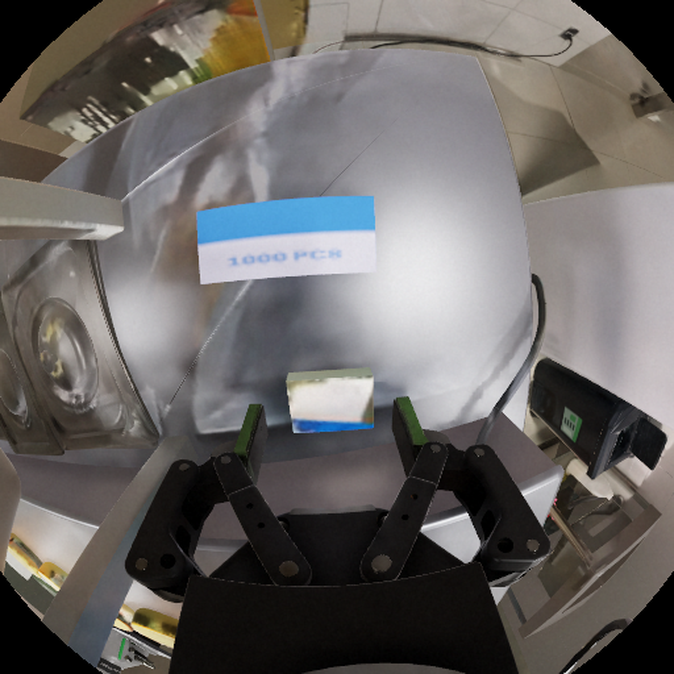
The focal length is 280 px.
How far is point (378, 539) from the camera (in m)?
0.069
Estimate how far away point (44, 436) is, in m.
0.171
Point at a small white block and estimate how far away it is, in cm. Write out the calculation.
Pixel: (319, 396)
Opposite edges: (289, 403), (373, 397)
Size in the image = √((373 - 289)² + (403 - 397)²) = 84 px
Real size ≈ 4.8 cm
Distance from the camera = focal length · real size / size in the image = 280 · 4.8 / 84 = 16.0 cm
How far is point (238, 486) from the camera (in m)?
0.092
